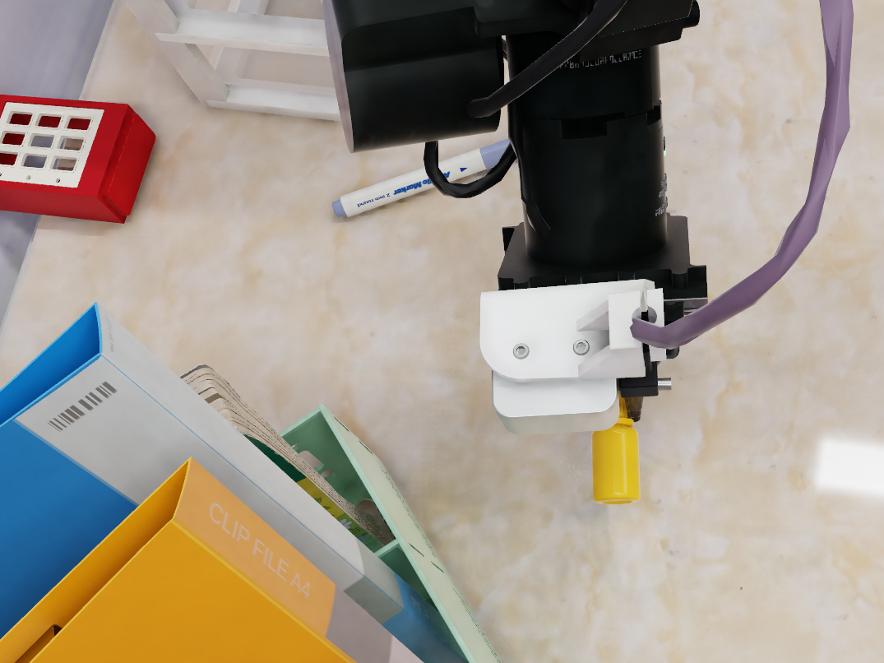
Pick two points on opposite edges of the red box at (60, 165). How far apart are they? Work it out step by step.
Real span ≈ 7.2 cm
Edges: (55, 216), (68, 99)
Span in the image = sqrt((68 - 55)^2 + (216 - 99)^2) = 118 px
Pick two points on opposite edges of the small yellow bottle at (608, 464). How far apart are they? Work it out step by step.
Real span ≈ 2.1 cm
Edges: (592, 465), (638, 463)
Span in the image = sqrt((638 - 592)^2 + (465 - 463)^2) = 46 px
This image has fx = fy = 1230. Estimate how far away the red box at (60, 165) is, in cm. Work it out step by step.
Depth = focal length * real span / span in the image = 1230 * 7.2 / 118 = 75.1 cm
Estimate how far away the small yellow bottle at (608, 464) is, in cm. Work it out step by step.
Depth = focal length * real span / span in the image = 1230 * 2.1 / 46 = 56.2 cm
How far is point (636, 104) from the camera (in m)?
0.45
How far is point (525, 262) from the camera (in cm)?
48.5
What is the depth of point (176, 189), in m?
0.77
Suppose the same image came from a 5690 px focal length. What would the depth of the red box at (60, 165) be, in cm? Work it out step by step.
Depth = focal length * real span / span in the image = 5690 * 7.2 / 118 = 347.2 cm
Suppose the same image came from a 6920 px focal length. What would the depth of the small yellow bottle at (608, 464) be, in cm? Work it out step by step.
Depth = focal length * real span / span in the image = 6920 * 2.1 / 46 = 315.9 cm
